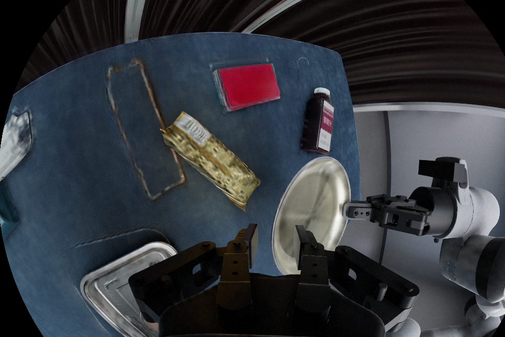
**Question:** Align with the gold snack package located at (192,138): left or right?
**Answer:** left

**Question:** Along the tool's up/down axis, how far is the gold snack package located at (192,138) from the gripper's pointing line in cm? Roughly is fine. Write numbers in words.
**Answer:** nine centimetres up

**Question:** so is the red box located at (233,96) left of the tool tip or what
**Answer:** yes

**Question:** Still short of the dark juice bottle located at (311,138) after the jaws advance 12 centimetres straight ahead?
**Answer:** yes

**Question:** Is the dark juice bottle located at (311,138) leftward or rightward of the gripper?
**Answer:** right

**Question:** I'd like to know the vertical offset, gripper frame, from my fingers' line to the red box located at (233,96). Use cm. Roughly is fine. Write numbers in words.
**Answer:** sixteen centimetres up

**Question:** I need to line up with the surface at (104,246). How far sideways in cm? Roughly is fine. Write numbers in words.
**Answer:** twenty-four centimetres left

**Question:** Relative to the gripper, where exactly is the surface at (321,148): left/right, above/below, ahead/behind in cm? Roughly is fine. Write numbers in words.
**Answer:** nine centimetres right / nine centimetres up / twenty-four centimetres forward

